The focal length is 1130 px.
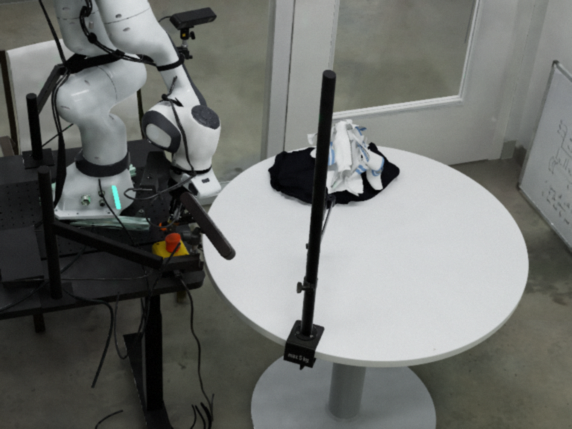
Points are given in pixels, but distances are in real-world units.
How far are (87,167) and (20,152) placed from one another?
102.6cm

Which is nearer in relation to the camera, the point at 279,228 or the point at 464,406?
the point at 279,228

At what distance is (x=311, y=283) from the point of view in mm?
2689

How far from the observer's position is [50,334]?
3.75 meters

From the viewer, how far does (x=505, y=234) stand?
3.17m

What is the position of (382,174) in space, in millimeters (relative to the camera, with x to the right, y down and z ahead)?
(284, -117, 3315)

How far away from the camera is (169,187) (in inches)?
102.39

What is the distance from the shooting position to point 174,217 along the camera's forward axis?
102.63 inches

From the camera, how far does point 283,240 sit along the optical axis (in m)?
3.10

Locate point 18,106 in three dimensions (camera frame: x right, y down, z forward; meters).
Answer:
(-0.864, -0.351, 3.646)

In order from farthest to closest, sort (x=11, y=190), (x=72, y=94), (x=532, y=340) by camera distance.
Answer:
(x=532, y=340)
(x=11, y=190)
(x=72, y=94)

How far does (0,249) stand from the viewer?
8.999ft

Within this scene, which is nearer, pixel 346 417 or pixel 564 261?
pixel 346 417

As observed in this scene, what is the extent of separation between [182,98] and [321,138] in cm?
35.9

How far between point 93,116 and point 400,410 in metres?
1.49

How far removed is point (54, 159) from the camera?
3083mm

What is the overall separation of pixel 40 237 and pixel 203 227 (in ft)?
1.96

